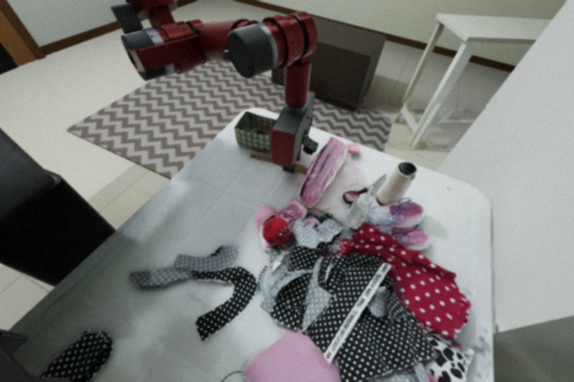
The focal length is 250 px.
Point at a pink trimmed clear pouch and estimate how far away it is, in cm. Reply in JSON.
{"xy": [322, 164], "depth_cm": 51.3}
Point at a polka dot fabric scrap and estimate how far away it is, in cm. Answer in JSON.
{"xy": [319, 304], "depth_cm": 39.7}
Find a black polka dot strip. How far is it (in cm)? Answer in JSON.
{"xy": [243, 285], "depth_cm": 43.7}
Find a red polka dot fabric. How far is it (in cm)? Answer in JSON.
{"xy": [413, 277], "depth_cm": 44.5}
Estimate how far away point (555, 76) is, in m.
0.569
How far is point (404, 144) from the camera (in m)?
1.844
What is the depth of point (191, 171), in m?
0.581
